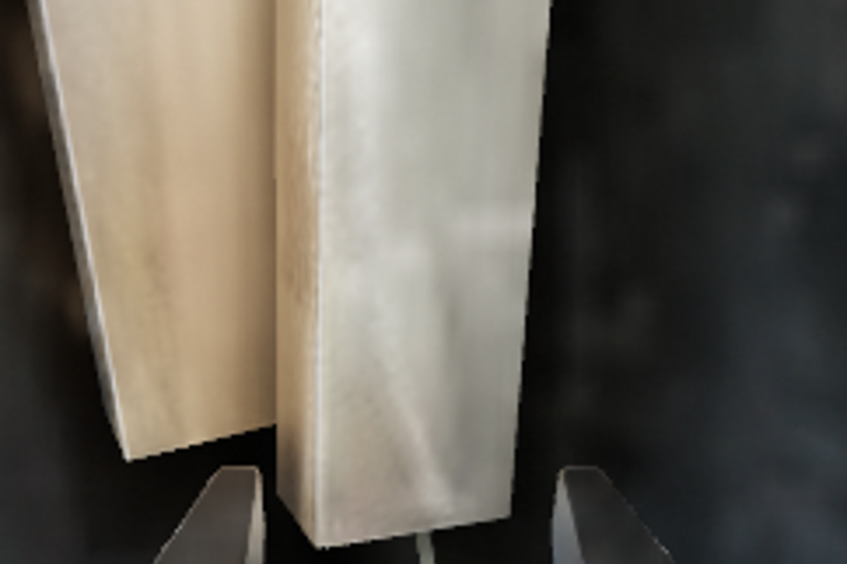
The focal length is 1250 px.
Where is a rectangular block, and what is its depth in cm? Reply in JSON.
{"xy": [418, 408], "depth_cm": 13.8}
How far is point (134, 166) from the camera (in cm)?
13.4
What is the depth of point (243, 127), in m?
0.136
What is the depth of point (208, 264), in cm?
14.1
